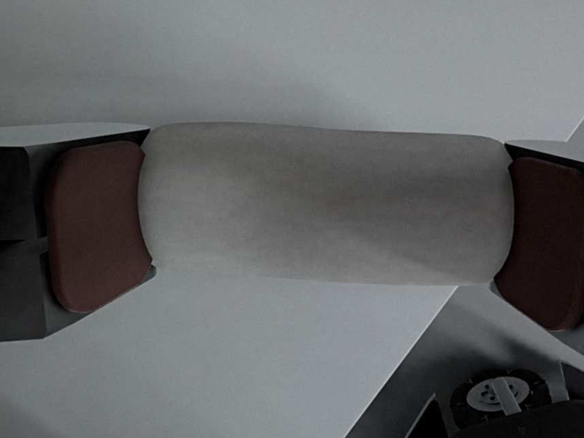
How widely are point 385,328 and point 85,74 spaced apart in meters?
0.127

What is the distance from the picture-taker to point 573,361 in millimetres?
976

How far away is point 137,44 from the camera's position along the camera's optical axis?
20.0 centimetres

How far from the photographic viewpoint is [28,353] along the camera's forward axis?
22.7 centimetres

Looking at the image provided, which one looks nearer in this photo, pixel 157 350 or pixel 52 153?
pixel 52 153

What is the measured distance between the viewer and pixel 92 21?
7.88 inches

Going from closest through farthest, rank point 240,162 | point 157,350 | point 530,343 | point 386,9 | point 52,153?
point 52,153 → point 240,162 → point 386,9 → point 157,350 → point 530,343

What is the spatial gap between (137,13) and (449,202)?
0.123 meters

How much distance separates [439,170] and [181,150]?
5.2cm

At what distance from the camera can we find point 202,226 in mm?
133

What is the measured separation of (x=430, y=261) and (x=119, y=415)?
15.1 cm

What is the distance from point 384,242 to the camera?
12.6 cm

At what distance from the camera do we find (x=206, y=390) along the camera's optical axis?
225 mm

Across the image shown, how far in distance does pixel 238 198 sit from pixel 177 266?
2.2 cm

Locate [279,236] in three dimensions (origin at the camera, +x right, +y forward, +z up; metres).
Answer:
(-0.003, 0.132, -0.004)

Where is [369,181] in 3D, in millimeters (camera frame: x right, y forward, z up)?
(15, 125, 7)

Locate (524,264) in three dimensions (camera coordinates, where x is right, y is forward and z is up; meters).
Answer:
(0.045, 0.120, -0.009)

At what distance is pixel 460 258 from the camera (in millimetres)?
126

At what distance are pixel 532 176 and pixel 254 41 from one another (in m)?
0.109

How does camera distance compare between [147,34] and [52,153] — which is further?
[147,34]

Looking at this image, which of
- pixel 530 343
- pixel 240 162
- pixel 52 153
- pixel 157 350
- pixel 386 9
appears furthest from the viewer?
pixel 530 343

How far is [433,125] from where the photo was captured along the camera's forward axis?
198 mm

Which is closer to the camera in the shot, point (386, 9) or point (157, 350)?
point (386, 9)
